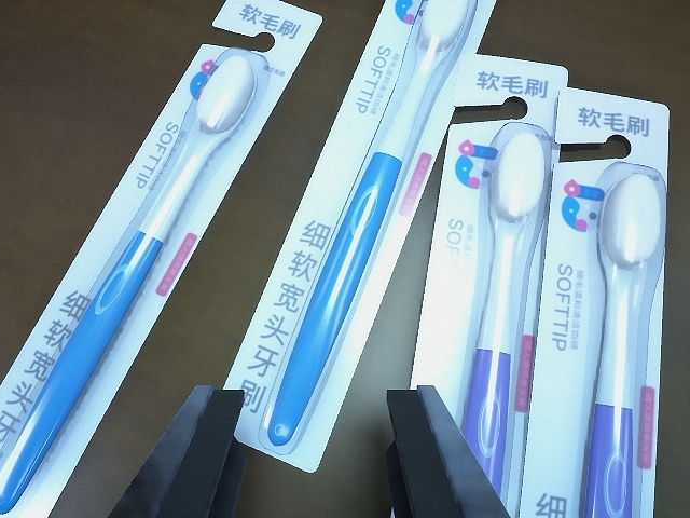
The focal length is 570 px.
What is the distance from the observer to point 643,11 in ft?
0.74

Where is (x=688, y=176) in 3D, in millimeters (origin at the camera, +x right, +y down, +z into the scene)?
(123, -30, 210)

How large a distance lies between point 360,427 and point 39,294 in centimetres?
13.2

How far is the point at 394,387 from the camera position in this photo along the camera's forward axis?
0.20 metres

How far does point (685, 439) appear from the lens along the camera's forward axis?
0.19m

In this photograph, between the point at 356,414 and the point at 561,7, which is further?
the point at 561,7

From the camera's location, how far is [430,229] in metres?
0.21

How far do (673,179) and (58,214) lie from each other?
23.2 centimetres

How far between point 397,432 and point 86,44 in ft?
0.70

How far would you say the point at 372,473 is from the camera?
0.636 ft

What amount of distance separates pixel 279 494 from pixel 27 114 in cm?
18.3

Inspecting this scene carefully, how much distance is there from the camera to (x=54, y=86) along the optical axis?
0.24 metres

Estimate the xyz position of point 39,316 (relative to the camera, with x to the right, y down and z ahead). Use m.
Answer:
(-0.116, 0.022, 0.214)

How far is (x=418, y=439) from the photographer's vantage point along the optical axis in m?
0.12

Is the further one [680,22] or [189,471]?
[680,22]

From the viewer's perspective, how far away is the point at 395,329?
204 mm

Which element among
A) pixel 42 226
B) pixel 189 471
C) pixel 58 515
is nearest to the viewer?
pixel 189 471
